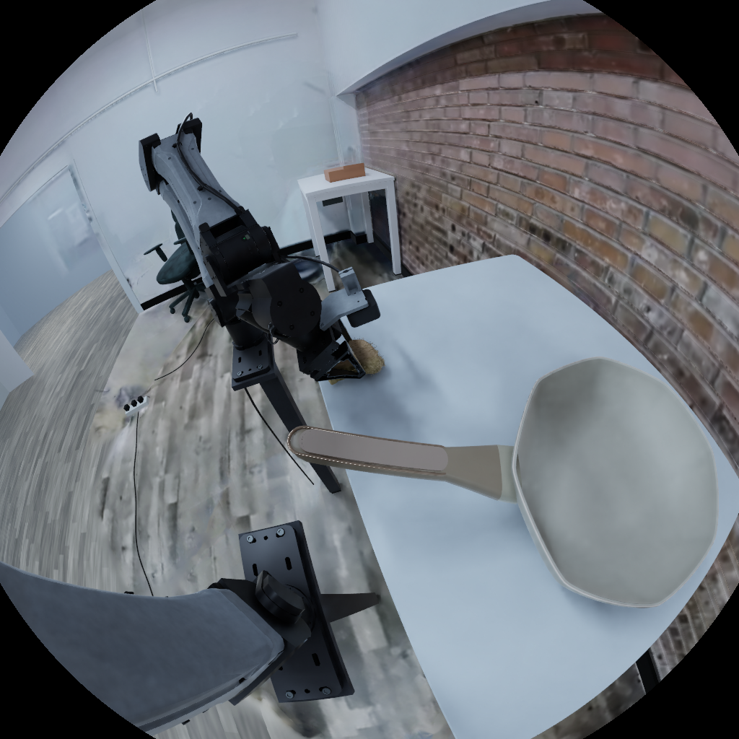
How much distance separates the camera from the cream pan at (629, 496)? Answer: 250 millimetres.
please estimate depth for pixel (455, 228) Answer: 1202 millimetres.
Which object lies further away from the lens, pixel (482, 280) or the brown hairy half-round chunk at (375, 364)? Answer: Pixel (482, 280).
What's the camera's distance to pixel (416, 519)? Answer: 300 millimetres.
What's the depth to pixel (509, 327)? Answer: 498 millimetres.
So how far away from us is pixel (368, 273) in this picture? Answer: 2211 millimetres.
